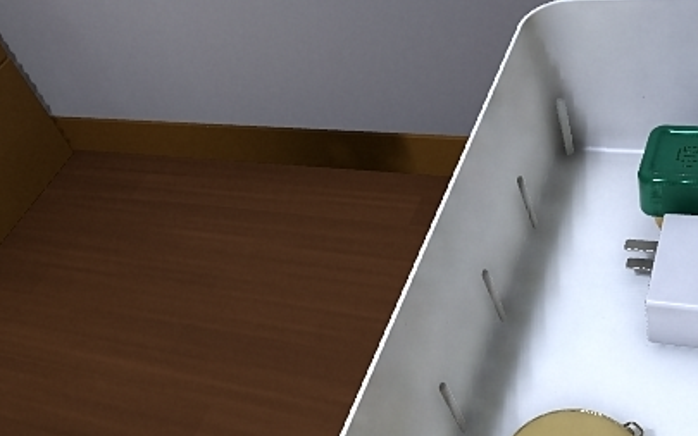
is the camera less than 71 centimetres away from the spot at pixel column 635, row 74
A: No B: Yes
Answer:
B
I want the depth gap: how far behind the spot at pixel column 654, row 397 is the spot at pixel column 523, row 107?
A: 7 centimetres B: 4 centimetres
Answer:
A
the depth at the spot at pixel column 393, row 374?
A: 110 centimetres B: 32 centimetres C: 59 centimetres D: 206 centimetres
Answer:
B
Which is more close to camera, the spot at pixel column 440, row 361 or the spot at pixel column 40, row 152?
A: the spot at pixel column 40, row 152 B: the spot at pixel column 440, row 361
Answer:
B
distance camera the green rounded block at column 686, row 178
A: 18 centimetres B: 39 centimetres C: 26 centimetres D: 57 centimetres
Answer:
B
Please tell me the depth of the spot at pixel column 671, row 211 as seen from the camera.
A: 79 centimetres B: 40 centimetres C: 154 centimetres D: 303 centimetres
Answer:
B
